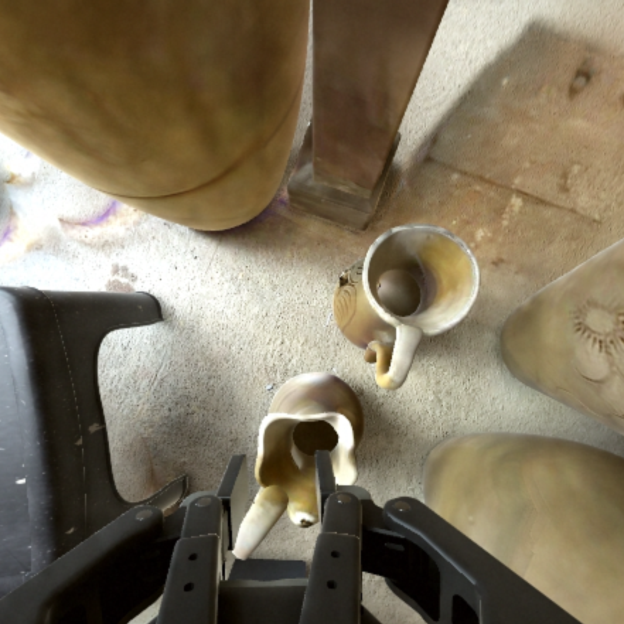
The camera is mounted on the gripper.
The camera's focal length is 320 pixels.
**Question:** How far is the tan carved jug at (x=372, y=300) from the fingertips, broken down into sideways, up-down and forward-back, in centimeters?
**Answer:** 9.1 centimeters right, 8.6 centimeters up and 21.1 centimeters forward.

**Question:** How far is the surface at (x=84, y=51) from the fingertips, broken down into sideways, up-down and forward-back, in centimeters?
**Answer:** 12.0 centimeters left, 23.2 centimeters up and 5.8 centimeters forward.

